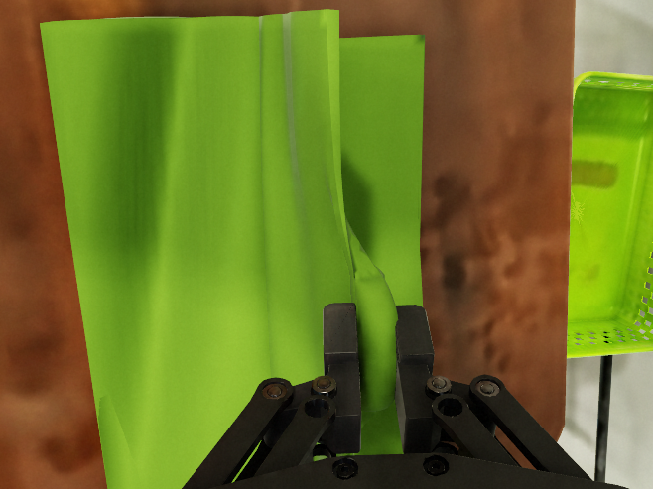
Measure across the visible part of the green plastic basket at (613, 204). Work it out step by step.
True size ≈ 27.2 cm
Edges: (642, 352), (649, 75)
Size in pixels = √((649 − 642)² + (352 − 75)²) = 277 px
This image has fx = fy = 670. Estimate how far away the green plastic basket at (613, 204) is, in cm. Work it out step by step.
Depth = focal length × true size / size in pixels = 670 × 27.2 / 277 = 65.8 cm
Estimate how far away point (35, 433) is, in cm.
23.4
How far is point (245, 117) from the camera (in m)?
0.208
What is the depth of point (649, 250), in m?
0.706
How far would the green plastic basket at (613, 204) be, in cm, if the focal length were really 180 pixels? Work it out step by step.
Depth = focal length × true size / size in pixels = 180 × 27.2 / 277 = 17.7 cm
